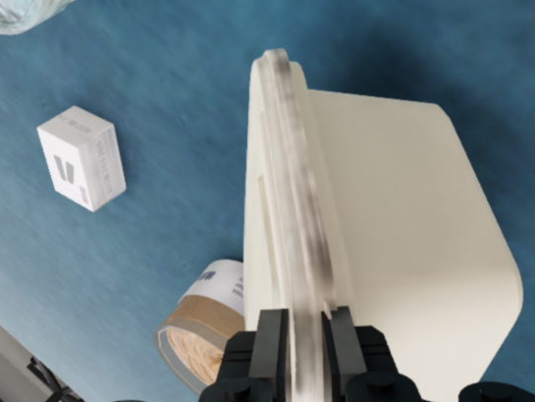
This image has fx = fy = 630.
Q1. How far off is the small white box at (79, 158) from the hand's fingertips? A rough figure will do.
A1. The gap is 0.27 m.

